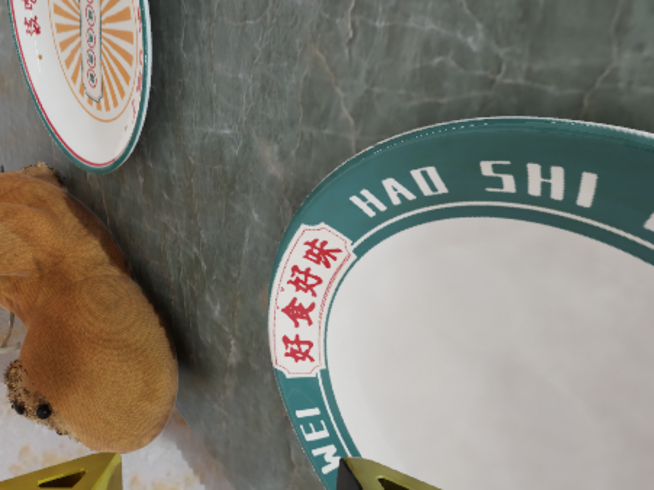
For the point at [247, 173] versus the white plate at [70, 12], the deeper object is the white plate at [70, 12].
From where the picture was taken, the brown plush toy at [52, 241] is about 280 mm away.
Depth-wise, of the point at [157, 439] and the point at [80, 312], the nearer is the point at [80, 312].
